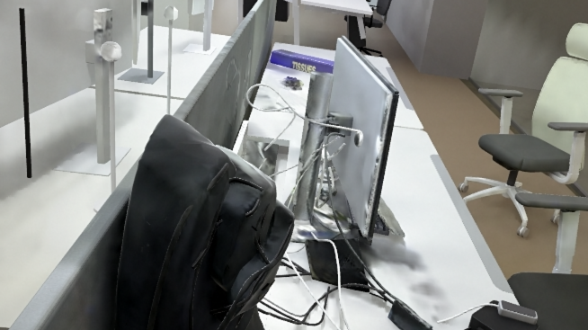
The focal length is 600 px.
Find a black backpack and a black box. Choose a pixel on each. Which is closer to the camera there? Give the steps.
Black backpack: at (198, 234), depth ≈ 69.5 cm
Black box: at (490, 323), depth ≈ 127.6 cm
Comparison: 69.5 < 127.6
Closer to the camera: black backpack
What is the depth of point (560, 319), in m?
1.92
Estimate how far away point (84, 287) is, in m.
0.63
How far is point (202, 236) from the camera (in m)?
0.70
